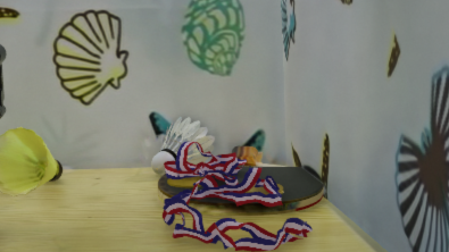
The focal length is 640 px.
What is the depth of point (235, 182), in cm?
60.5
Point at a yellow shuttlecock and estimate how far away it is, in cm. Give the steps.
Pixel: (13, 157)
Edge pixels: (6, 131), (34, 189)
Span in pixels = sqrt((34 - 6)**2 + (189 - 131)**2) = 64 px
Real span ~ 6.6 cm
Depth = focal length * real span / span in pixels = 640 * 6.6 / 64 = 66.0 cm
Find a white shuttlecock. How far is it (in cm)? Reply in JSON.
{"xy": [199, 133], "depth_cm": 75.4}
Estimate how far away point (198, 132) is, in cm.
75.5
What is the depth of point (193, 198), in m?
0.565
